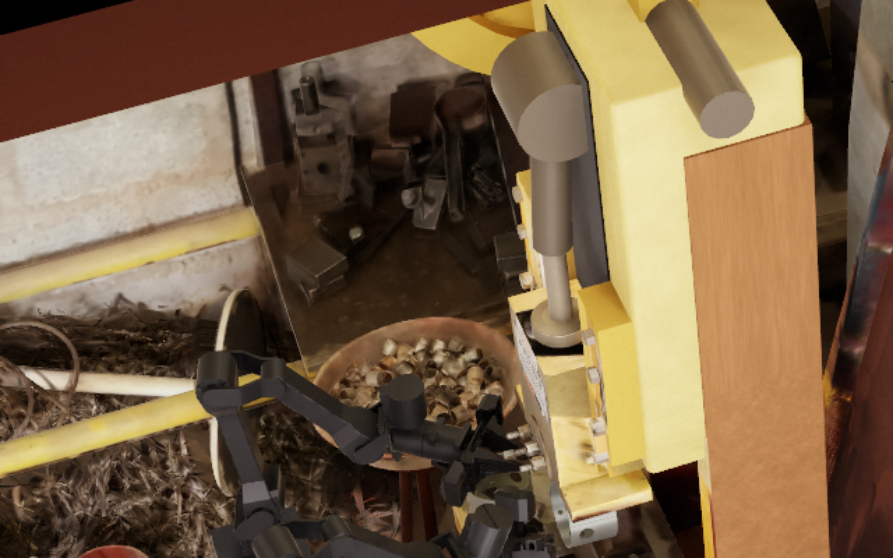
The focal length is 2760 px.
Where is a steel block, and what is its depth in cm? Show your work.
Location: (320, 260)
Edge pixels: (297, 282), (338, 251)
Span in pixels = √((338 − 297)² + (282 − 251)²) = 51 px
True span ≈ 9.7 cm
Depth = focal length × true span ÷ span in pixels = 2760 × 9.7 ÷ 51 = 524.9 cm
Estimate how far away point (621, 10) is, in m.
3.547
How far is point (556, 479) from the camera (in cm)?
396.4
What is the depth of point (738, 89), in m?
3.364
